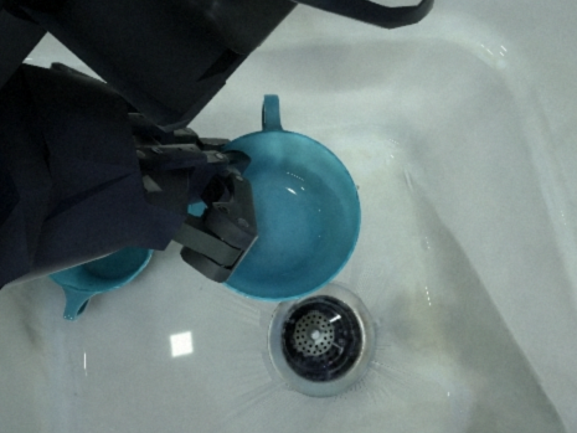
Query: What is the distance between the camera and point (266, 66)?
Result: 340 mm
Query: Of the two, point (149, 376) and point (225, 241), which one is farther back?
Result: point (149, 376)
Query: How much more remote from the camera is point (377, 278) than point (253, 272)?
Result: 194 mm
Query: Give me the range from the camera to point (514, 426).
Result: 398 mm
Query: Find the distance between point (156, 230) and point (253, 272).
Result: 131 mm
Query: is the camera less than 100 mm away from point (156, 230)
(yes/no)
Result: no
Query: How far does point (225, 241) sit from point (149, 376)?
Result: 321 mm
